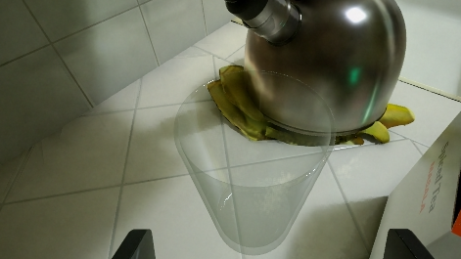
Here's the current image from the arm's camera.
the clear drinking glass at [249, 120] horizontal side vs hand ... Left.
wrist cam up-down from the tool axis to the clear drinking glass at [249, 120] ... Up by 1.5 cm.
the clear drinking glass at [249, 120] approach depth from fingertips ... 9.7 cm.
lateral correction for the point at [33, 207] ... Left by 21.3 cm.
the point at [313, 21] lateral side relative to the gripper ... Right.
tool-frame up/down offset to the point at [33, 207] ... Down by 7.6 cm.
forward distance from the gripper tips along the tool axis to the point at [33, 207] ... 11.6 cm.
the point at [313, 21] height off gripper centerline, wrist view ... Up by 9.0 cm.
